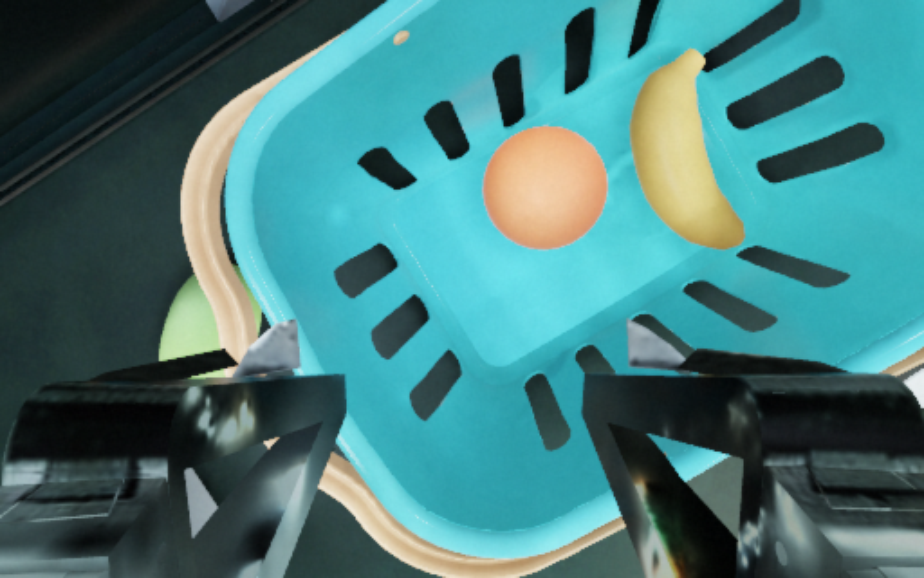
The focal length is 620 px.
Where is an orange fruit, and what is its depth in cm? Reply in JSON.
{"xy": [551, 174], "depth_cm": 27.1}
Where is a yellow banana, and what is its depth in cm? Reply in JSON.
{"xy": [683, 154], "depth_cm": 28.8}
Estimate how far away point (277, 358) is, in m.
0.115
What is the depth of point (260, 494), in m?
0.109
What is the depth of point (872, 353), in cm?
19.7
